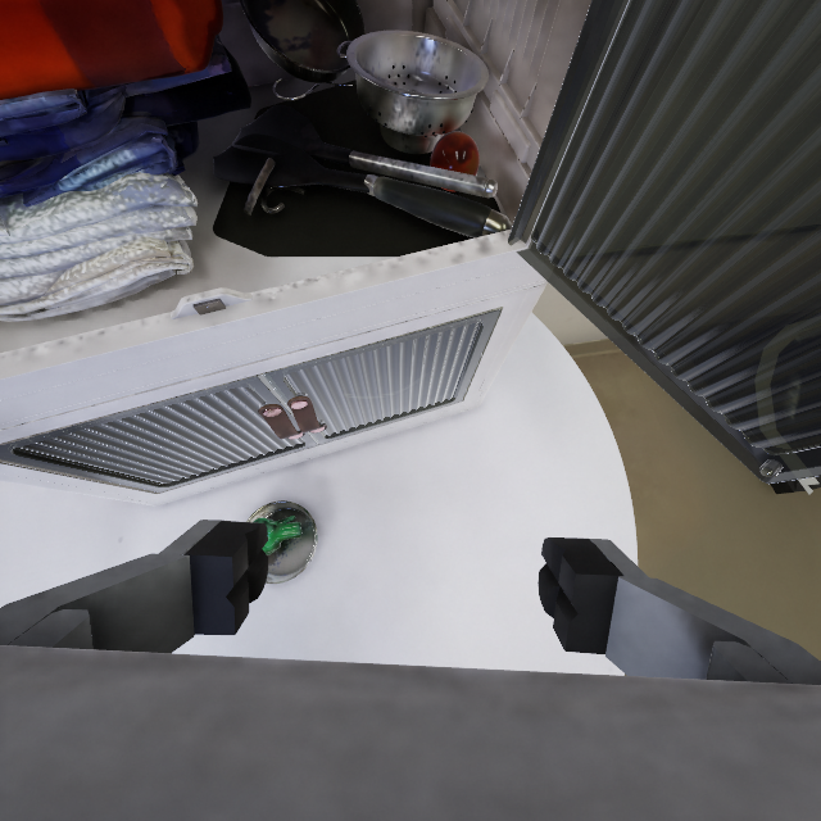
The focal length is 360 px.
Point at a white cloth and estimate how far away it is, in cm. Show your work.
Location: (100, 241)
Edges: (86, 191), (106, 302)
Span in pixels = √((106 − 86)² + (302 − 191)²) = 113 px
True span ≈ 6.7 cm
Depth = focal length × true span / span in pixels = 360 × 6.7 / 113 = 21.3 cm
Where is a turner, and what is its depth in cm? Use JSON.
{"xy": [275, 118], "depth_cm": 30.3}
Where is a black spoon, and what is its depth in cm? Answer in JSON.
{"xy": [300, 169], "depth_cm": 27.5}
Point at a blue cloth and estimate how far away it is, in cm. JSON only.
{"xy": [166, 130], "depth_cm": 19.3}
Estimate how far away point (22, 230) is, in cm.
19.3
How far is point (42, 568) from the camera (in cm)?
44.7
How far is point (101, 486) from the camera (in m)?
0.363
